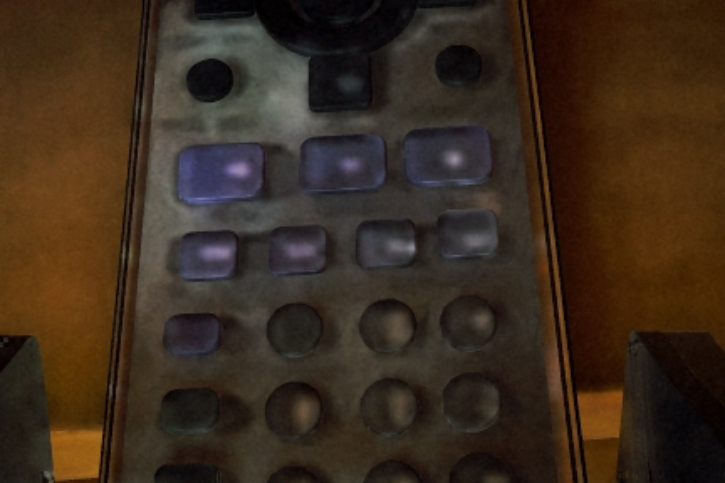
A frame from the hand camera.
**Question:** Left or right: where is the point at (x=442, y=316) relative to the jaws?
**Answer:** Right, judging by the image.

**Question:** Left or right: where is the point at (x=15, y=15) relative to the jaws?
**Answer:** Left, judging by the image.

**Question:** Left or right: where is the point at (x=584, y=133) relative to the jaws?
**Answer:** Right, judging by the image.

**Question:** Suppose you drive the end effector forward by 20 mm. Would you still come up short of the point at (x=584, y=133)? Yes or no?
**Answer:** Yes.

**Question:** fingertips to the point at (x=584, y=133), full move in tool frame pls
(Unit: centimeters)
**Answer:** Go 3 cm to the right, 2 cm up and 4 cm forward.

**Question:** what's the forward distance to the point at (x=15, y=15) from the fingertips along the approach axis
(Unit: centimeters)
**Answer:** Approximately 6 cm.

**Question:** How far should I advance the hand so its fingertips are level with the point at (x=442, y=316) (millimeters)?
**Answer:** 8 mm in the pointing direction.

